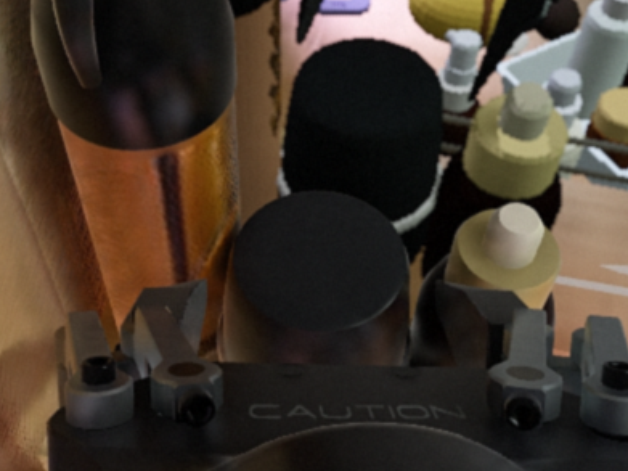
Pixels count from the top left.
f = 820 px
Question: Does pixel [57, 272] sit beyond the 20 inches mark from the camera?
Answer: No.

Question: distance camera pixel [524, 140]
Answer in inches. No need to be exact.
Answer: 9 inches.

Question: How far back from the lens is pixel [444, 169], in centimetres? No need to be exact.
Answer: 26 centimetres.

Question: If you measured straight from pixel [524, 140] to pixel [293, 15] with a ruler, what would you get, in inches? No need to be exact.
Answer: 3 inches.

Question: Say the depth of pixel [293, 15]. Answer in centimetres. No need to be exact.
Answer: 22 centimetres.

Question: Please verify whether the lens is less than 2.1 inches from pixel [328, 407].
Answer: No.

